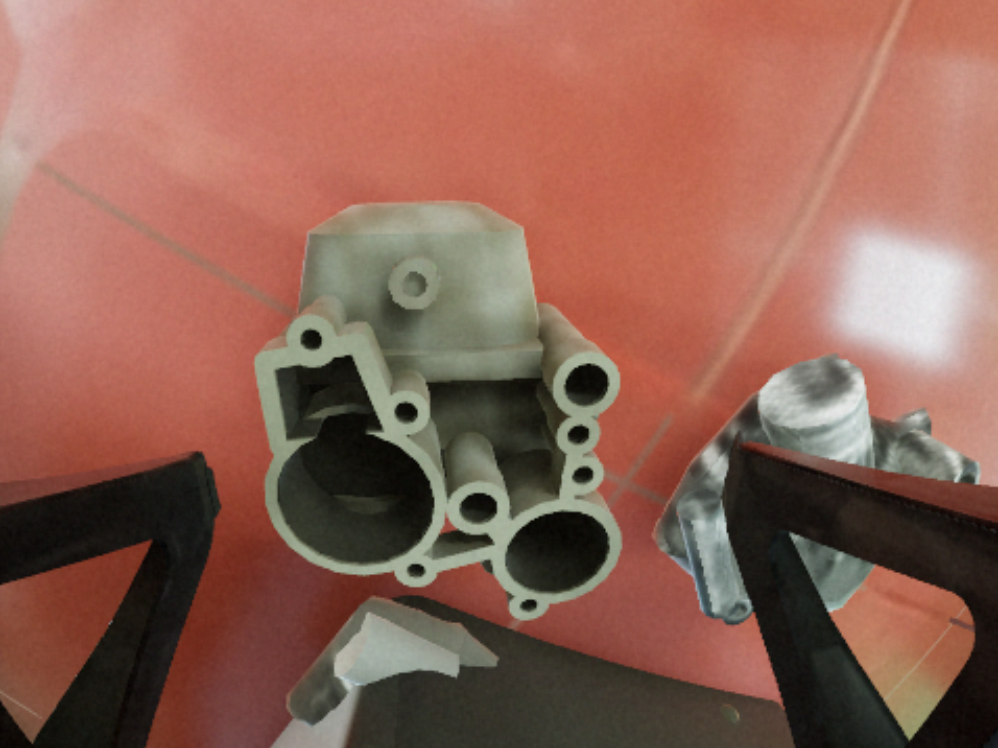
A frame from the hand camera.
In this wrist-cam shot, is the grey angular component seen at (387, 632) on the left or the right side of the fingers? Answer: Left
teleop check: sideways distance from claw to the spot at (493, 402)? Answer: Right: 0.005 meters
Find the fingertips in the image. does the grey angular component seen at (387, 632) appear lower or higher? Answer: Lower
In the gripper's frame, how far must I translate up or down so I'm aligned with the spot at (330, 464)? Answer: Down: 0.016 meters
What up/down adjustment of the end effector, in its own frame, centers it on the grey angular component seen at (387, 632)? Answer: Down: 0.083 meters
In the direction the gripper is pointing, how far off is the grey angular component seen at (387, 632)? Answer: 0.042 meters
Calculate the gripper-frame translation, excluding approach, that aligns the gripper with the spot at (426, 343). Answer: Left: 0.009 meters, up: 0.015 meters
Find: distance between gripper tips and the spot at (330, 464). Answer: 0.049 meters
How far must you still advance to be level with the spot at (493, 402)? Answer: 0.038 meters
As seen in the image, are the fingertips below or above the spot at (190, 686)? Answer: Above
